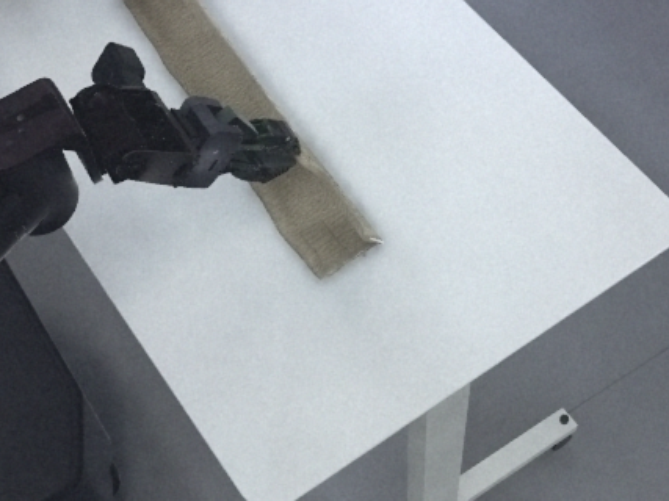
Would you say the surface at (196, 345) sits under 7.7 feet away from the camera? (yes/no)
Yes
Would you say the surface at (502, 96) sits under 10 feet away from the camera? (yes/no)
Yes
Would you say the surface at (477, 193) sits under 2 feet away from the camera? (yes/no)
No
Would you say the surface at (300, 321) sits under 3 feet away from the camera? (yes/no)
No
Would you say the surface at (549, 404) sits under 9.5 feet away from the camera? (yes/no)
Yes
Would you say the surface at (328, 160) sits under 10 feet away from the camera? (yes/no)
Yes
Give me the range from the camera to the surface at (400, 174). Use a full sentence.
The surface at (400, 174) appears at a camera distance of 4.5 feet.
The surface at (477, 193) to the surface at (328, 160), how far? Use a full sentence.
The segment joining the surface at (477, 193) and the surface at (328, 160) has a length of 0.6 feet.
